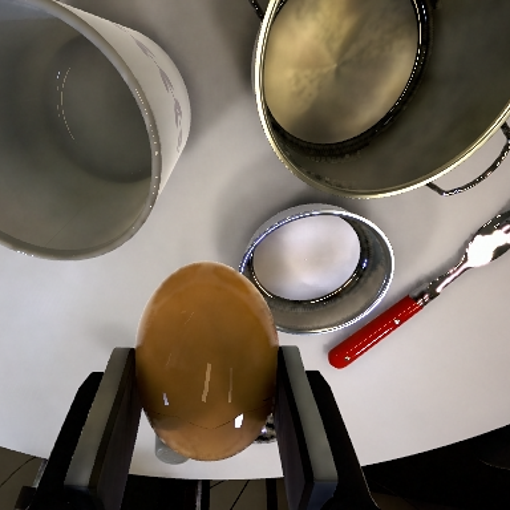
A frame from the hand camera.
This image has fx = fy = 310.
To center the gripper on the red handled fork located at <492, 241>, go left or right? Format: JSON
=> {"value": "right"}
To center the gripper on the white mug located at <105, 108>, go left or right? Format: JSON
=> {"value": "left"}
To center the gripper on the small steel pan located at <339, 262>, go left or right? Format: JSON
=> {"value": "right"}
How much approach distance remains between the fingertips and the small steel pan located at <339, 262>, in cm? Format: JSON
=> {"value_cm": 12.5}
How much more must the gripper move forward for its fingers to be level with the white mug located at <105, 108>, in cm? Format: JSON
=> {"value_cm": 12.5}
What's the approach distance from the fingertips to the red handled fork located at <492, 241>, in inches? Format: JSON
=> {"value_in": 4.6}
